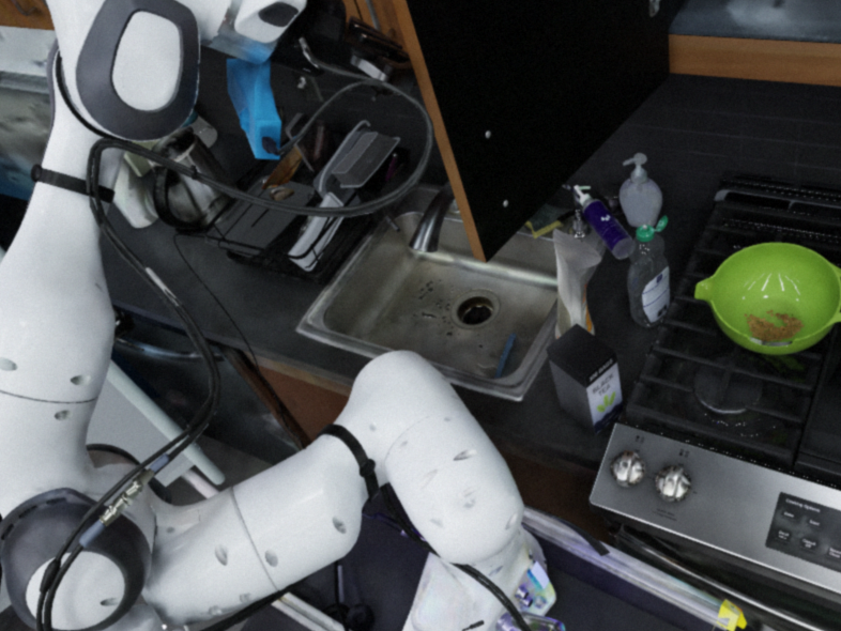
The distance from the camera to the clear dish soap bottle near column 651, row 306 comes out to 1.34 metres.
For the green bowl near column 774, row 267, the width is 0.19 metres.
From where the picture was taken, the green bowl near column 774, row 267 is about 1.22 metres away.
